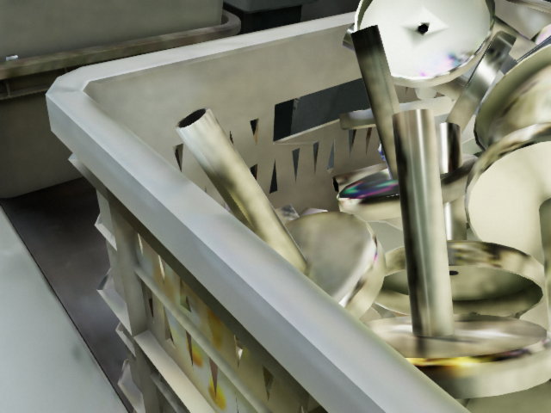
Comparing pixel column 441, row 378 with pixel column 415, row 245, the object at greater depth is pixel column 415, row 245.
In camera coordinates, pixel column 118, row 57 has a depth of 60.5 cm.
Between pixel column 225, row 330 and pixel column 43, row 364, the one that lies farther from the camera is pixel column 43, row 364.
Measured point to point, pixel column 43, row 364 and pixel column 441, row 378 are 18.3 cm apart.
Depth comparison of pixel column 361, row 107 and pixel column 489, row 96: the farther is pixel column 361, row 107.
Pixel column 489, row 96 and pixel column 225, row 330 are 15.2 cm apart.
